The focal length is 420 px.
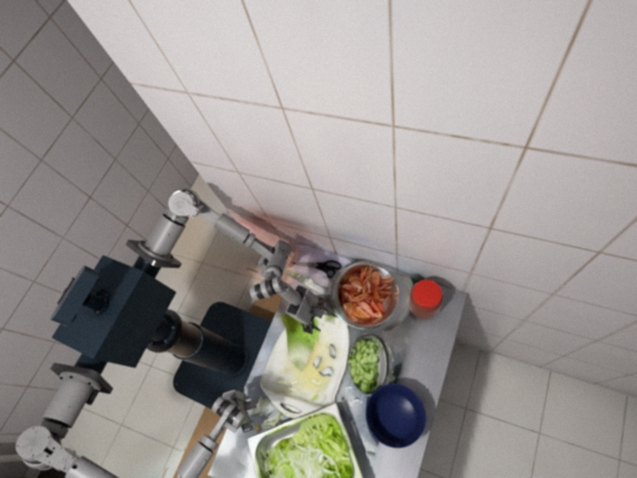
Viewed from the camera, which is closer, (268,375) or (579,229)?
(579,229)

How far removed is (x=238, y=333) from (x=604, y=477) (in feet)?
6.327

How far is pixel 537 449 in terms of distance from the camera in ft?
6.907

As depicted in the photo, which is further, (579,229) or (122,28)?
(579,229)

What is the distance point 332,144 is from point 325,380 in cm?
90.5

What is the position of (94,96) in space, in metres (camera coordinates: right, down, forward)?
(-1.122, -0.711, 2.120)

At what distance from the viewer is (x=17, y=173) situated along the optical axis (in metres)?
1.882

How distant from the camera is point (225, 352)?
6.515 feet

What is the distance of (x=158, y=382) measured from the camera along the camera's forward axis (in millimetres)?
2539

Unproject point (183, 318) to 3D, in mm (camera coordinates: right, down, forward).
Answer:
(-852, 501, 2681)

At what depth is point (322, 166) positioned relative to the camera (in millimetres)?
1118

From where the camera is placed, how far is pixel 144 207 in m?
2.699

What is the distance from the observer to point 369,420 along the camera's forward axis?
141.3 centimetres

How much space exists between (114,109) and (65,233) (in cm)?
70.2

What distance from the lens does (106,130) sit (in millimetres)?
2251

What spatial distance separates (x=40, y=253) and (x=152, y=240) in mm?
1148

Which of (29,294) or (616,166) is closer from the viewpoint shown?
(616,166)
